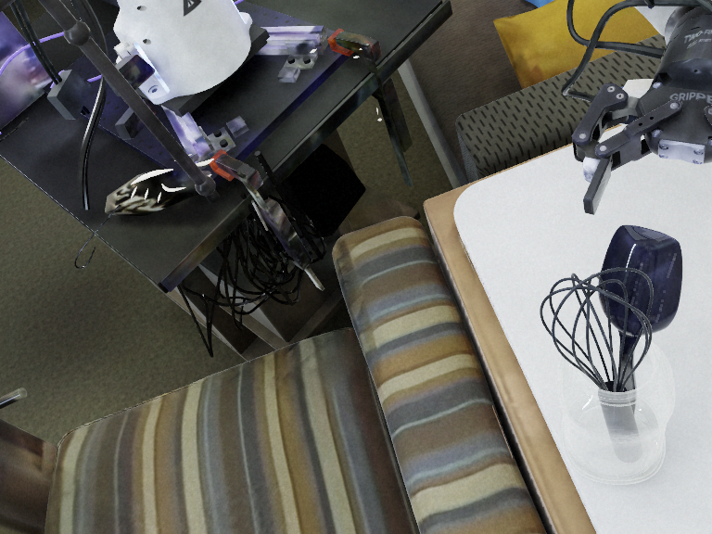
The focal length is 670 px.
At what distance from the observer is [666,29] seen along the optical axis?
537 mm

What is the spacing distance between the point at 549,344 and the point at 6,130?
90.6cm

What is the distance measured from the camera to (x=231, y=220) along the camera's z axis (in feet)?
2.73

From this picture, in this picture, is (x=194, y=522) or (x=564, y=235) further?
(x=194, y=522)

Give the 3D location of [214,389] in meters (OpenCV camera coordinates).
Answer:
(-0.226, 0.196, 1.076)

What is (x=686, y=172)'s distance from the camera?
2.442 feet

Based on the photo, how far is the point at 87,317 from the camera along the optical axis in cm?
184.4

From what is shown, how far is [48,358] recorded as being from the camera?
1.80 m

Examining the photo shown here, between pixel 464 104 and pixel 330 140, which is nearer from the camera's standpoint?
pixel 464 104

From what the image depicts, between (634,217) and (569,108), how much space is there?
247 millimetres

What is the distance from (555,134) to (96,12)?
848 millimetres

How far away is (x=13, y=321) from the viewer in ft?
6.30

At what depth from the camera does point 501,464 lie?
680 mm

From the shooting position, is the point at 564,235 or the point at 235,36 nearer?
the point at 564,235

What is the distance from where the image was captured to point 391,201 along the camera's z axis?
1.38m

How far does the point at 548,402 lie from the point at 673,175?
0.995 feet

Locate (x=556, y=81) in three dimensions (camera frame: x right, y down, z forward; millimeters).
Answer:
(283, -262, 952)
